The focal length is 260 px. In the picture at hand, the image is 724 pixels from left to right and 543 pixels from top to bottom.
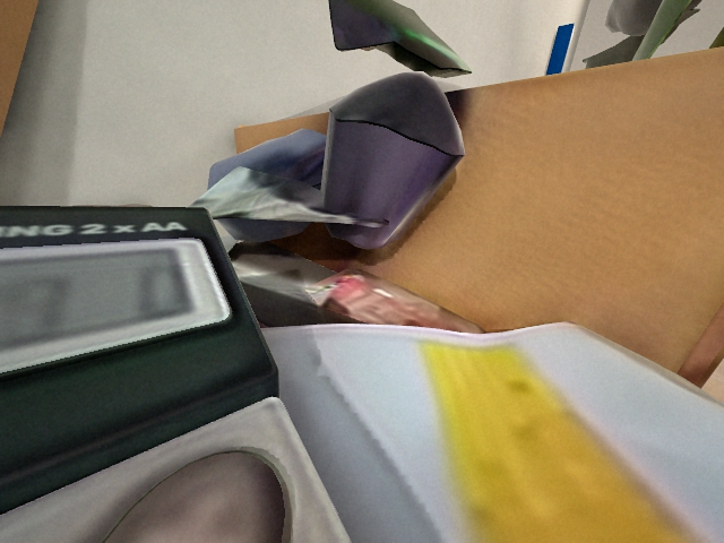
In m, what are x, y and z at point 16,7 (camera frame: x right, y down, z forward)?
(-0.149, -0.114, 0.111)

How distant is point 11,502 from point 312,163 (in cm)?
13.3

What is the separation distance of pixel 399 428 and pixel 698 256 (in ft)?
0.337

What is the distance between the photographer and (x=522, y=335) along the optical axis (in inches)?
3.71

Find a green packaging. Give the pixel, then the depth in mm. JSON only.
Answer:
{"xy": [385, 20], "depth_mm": 104}

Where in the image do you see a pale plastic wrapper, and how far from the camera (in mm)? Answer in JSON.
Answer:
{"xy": [294, 203], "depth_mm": 115}

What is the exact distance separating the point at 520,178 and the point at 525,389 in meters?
0.075

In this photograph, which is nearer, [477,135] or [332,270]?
[477,135]

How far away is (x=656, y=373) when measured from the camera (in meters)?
0.074

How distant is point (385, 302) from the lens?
0.129 meters

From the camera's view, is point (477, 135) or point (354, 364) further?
point (477, 135)

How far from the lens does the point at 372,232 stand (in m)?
0.111

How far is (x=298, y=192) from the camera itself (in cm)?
12.0

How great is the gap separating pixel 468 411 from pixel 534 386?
24 millimetres

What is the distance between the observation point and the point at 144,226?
67mm

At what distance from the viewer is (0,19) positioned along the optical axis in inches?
4.26

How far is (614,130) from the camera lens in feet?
0.263

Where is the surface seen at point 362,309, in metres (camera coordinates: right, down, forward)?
(0.000, 0.018, 0.123)

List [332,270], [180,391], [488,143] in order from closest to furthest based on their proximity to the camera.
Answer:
[180,391]
[488,143]
[332,270]
